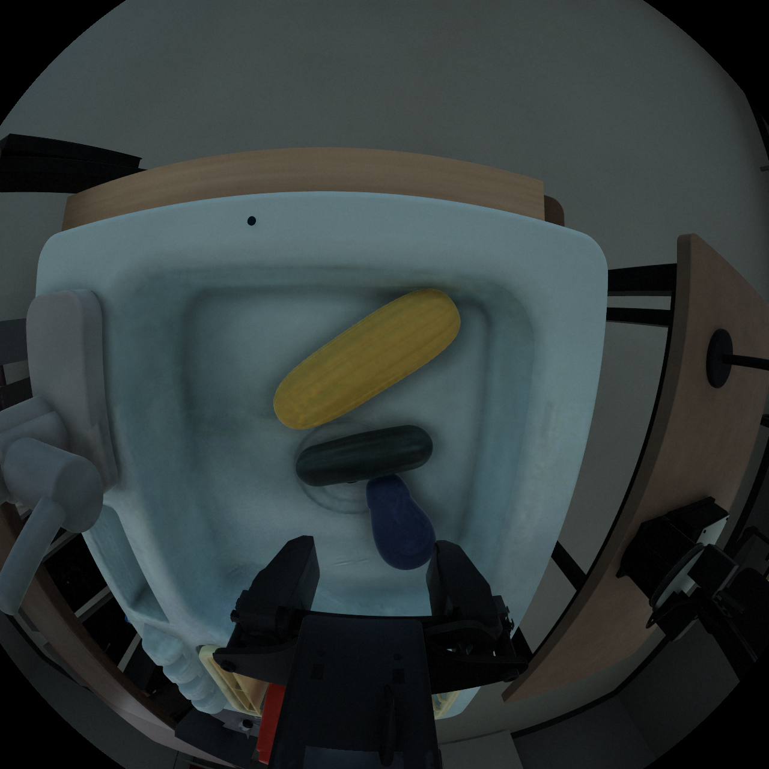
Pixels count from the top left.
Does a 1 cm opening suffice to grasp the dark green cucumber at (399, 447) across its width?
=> No.
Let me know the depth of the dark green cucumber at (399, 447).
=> Approximately 14.7 cm.
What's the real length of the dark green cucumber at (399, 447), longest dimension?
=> Approximately 6.9 cm.
